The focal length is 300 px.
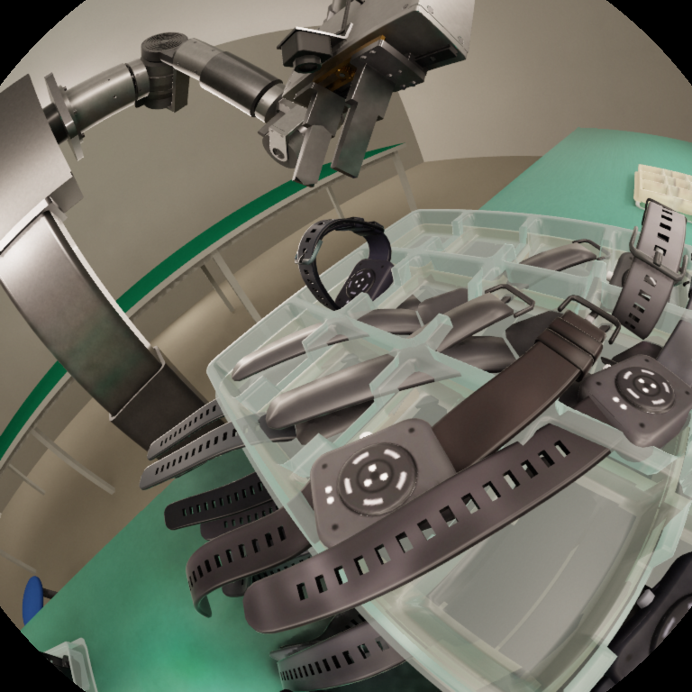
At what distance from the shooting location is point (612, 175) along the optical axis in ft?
1.242

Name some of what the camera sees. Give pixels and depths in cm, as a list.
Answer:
- buckled watch [366, 277]: 20.0 cm

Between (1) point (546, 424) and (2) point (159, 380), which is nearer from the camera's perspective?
(1) point (546, 424)

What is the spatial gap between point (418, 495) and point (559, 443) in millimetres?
44

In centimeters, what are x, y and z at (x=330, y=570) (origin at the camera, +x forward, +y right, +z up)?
(6.4, -0.4, -6.0)

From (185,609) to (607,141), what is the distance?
4.801 feet

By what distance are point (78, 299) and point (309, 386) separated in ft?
1.529

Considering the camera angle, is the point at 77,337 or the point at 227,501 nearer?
the point at 227,501

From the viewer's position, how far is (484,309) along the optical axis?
128 mm

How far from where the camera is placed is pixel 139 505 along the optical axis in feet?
4.002

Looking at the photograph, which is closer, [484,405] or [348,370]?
[484,405]

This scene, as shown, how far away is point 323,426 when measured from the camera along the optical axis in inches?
5.18

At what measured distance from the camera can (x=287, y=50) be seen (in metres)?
0.115

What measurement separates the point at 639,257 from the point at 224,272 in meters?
1.637

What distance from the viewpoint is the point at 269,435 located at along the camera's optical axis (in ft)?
0.444

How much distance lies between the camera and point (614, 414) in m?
0.062

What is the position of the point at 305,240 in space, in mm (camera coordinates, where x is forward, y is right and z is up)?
(171, -25, 64)

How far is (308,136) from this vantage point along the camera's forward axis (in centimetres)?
16.5
